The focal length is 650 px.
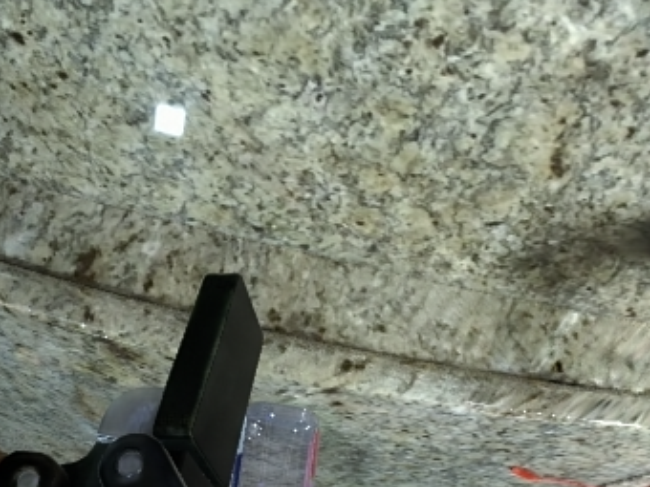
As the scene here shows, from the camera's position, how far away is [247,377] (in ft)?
0.421

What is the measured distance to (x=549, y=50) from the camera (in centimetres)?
35.0

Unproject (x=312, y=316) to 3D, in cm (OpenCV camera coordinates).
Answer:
(-1.0, 5.7, 51.3)

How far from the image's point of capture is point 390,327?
520mm

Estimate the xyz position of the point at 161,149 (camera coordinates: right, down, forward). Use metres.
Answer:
(-0.121, -0.066, 0.469)

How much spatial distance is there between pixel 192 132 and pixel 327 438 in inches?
11.44

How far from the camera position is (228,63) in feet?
1.302

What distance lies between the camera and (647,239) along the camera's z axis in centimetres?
47.1

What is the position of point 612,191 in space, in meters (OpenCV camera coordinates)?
(0.205, -0.036, 0.435)

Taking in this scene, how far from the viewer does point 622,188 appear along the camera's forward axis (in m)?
0.430

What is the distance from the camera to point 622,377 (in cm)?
53.0

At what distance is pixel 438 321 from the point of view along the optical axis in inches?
20.91

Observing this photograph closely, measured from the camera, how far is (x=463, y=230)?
493 mm
